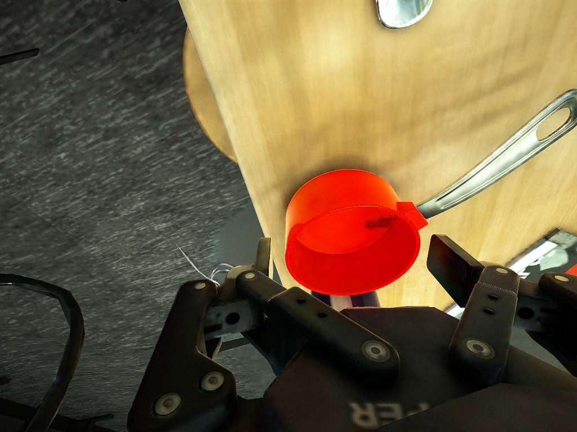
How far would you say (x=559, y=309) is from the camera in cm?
10.5

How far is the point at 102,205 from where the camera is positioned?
1.416 m

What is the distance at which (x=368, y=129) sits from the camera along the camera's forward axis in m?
0.146

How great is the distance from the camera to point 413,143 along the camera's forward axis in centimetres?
15.2

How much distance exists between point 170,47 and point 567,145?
112.2cm

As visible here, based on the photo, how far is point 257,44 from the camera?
0.121 meters

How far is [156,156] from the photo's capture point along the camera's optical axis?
48.84 inches

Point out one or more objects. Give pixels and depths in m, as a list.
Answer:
- red measuring cup (338, 222): 0.183 m

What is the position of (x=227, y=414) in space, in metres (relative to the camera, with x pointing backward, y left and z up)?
(-0.067, 0.014, -0.047)

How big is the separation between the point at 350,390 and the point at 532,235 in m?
0.206

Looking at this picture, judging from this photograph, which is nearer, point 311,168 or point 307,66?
point 307,66

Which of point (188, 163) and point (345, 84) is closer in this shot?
point (345, 84)

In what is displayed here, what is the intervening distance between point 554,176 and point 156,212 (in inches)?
60.08

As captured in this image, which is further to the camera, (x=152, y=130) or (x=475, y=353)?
(x=152, y=130)

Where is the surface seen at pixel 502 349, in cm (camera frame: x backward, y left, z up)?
(-7.1, -5.4, -3.3)

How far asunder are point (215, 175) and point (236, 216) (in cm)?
26.2

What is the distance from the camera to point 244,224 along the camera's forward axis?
4.976 feet

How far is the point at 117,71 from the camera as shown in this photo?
1.016 metres
